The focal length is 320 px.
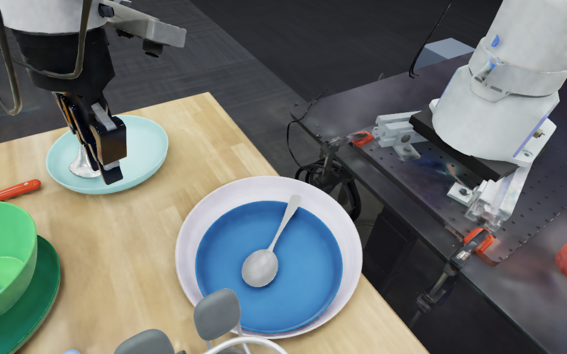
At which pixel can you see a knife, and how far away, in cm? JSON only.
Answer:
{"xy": [26, 185], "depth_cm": 47.4}

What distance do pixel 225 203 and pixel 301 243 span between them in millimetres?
132

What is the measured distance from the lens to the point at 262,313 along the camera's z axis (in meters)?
0.374

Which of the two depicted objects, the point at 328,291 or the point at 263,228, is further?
the point at 263,228

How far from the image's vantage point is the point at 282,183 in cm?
51.3

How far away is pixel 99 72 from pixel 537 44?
495mm

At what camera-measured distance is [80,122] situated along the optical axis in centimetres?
33.9

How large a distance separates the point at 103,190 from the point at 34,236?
0.133 meters

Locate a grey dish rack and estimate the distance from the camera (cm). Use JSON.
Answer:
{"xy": [225, 307], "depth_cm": 26.0}

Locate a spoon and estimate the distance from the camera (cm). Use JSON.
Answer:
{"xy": [266, 267], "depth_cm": 41.3}

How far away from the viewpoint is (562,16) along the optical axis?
35.9 centimetres

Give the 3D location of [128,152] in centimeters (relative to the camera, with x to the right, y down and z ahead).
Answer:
(-26.7, -4.3, 55.3)

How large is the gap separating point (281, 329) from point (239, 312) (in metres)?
0.107

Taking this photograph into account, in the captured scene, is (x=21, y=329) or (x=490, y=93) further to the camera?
(x=490, y=93)

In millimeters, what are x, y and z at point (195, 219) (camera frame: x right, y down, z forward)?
(-126, 60, 455)

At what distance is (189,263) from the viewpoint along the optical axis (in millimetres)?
415

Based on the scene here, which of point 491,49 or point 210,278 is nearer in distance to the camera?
point 210,278

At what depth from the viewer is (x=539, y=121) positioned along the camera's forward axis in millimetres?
445

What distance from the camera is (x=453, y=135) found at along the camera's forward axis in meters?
0.504

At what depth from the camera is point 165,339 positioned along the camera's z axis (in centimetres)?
24.0
